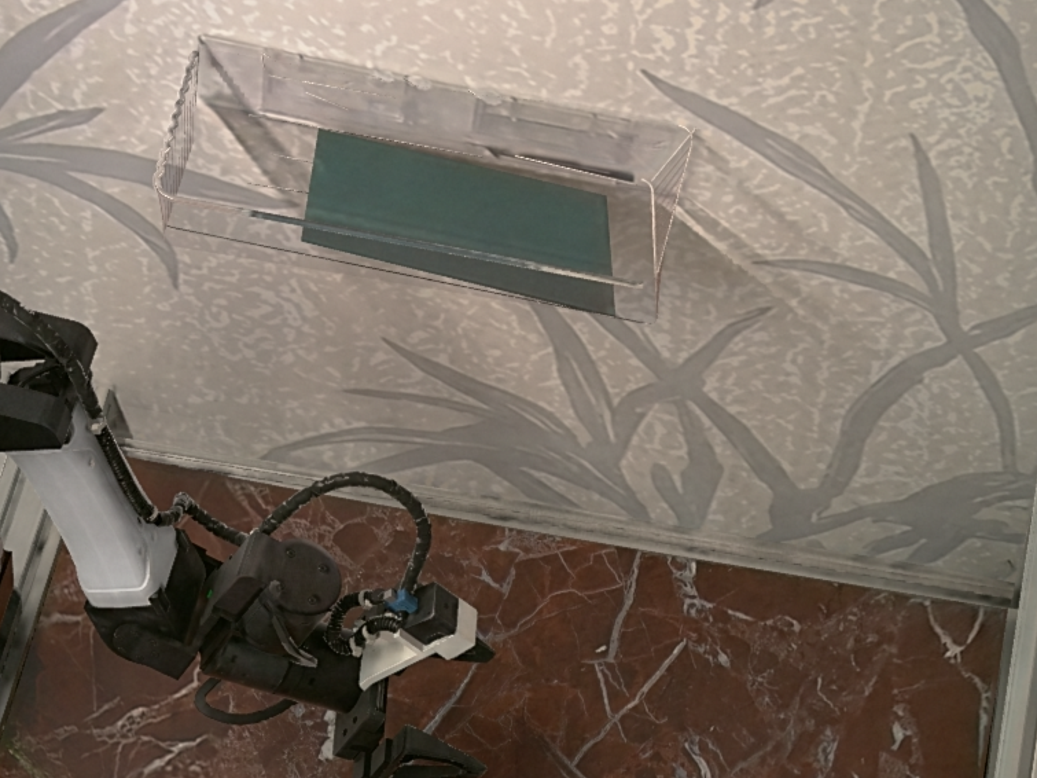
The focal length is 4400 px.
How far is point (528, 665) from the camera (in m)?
3.235
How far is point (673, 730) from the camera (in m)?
3.202
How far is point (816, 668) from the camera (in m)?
3.242
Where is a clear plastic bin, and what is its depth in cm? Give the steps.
Position in the image: (220, 175)
Endpoints: (163, 139), (670, 227)
Apparent size = √((670 - 163)² + (227 - 139)²) = 515 px
Real size ≈ 36.0 cm
Depth = focal length × real size / apparent size = 4400 × 36.0 / 515 = 307.6 cm
